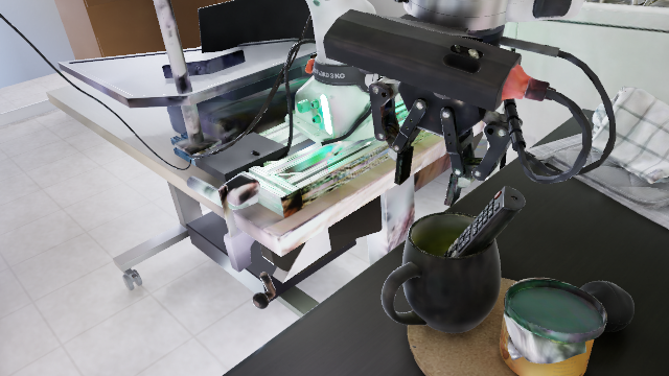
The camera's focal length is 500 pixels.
How far into the scene is the black remote control at <468, 240>, counting from the camera? Round it. Reply in plain English.
It's 50 cm away.
How far does the camera sit from the round green lid at <551, 306>? Round it. Reply in plain English.
Looks like 48 cm.
Can you tell how far the grey placemat at <663, 212> is from the camera? Round it. Reply in plain English.
Estimated at 71 cm.
What's the range from the camera to point <560, 224>? Round it. Reply in plain English.
Roughly 72 cm from the viewpoint.
Could you tell me how far apart the black remote control at <468, 240> and the round green lid at <551, 306> really are? Round it. Reply in plain English.
That's roughly 10 cm.
In terms of depth, which comes first from the camera: point <569, 281> or point <258, 66>? Reply in plain English.
Point <569, 281> is closer.
Which has the lower depth value, point <431, 71> or point <462, 146>? Reply in plain English.
Point <431, 71>, I think.
